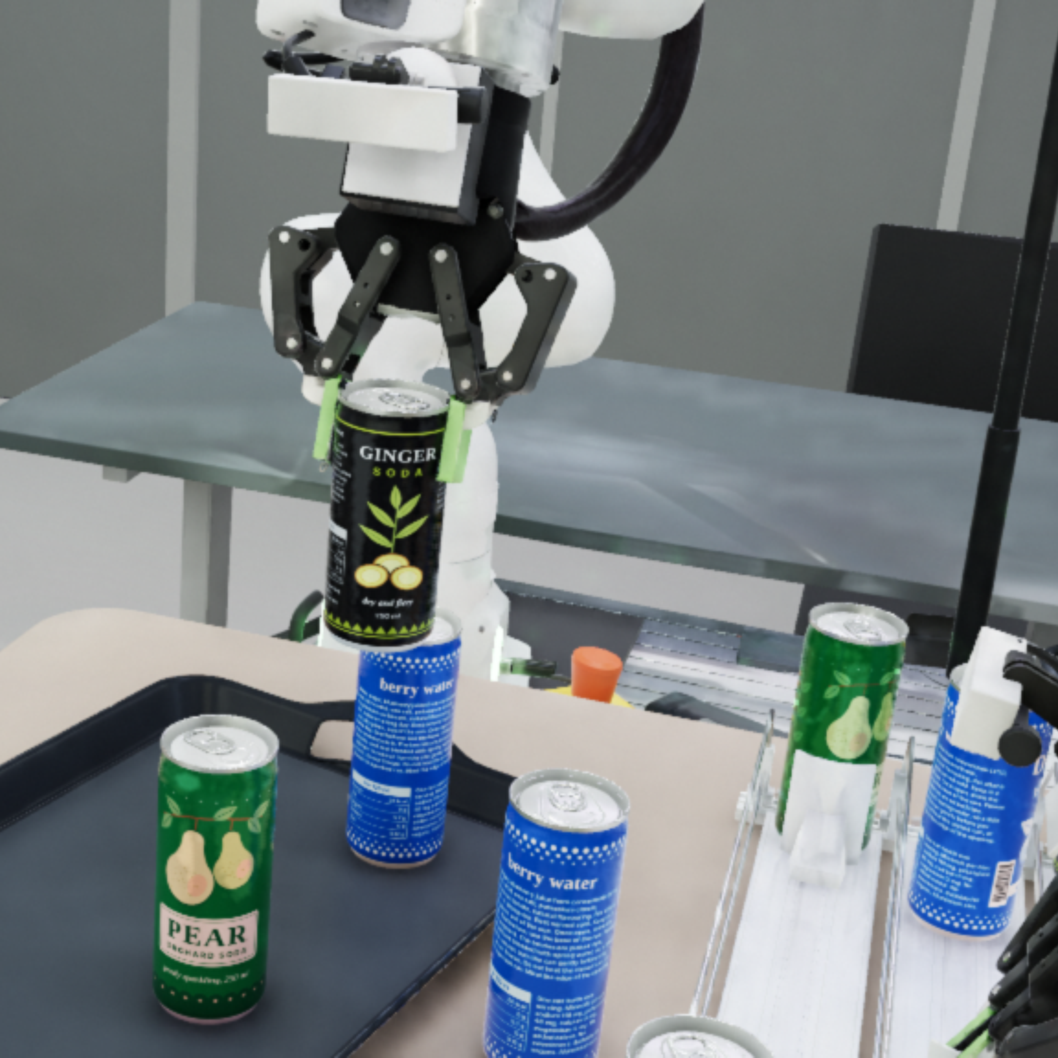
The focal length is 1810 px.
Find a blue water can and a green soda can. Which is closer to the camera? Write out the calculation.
Blue water can: pixel (405, 768), depth ≈ 92.8 cm
Green soda can: pixel (199, 825), depth ≈ 77.7 cm
Compare the depths: 77.7 < 92.8
Closer to the camera: green soda can
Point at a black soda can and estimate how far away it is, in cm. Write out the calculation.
Location: (401, 454)
Opposite edges: (378, 651), (395, 378)
Size in pixels = √((395 − 378)² + (651 − 378)²) = 274 px
True size ≈ 12.6 cm
Depth = focal length × true size / size in pixels = 1810 × 12.6 / 274 = 83.2 cm
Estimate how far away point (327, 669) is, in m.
1.189
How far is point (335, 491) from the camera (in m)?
0.815
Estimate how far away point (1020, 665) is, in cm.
65.6
